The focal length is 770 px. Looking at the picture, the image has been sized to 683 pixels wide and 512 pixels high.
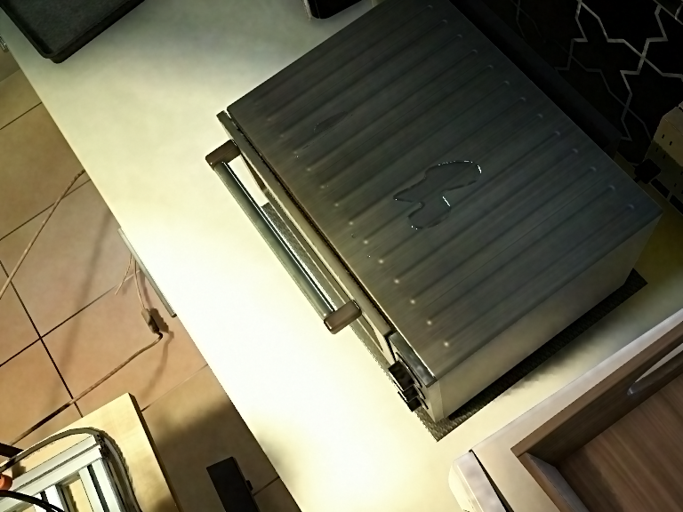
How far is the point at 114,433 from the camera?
1231 millimetres

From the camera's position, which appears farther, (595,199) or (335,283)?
(335,283)

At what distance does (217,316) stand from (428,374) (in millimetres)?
426

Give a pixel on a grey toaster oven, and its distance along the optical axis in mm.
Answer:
[388, 106], 897 mm

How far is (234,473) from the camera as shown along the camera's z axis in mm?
1842

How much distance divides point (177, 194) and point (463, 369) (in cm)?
58.1

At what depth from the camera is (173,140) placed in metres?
1.233

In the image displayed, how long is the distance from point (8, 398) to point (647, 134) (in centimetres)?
180.9

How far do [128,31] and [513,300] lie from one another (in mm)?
878

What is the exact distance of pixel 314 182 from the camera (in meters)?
0.875

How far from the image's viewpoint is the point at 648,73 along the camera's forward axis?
92.3 cm

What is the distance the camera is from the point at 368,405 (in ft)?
3.376

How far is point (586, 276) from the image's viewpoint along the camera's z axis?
824 millimetres

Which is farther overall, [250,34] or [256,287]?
[250,34]

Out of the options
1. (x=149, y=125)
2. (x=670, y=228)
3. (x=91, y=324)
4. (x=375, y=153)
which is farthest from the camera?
(x=91, y=324)

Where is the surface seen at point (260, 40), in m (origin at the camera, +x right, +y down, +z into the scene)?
(-0.134, -0.356, 1.279)

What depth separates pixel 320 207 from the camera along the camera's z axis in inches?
33.94

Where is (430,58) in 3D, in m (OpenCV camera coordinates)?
(0.105, -0.233, 0.911)
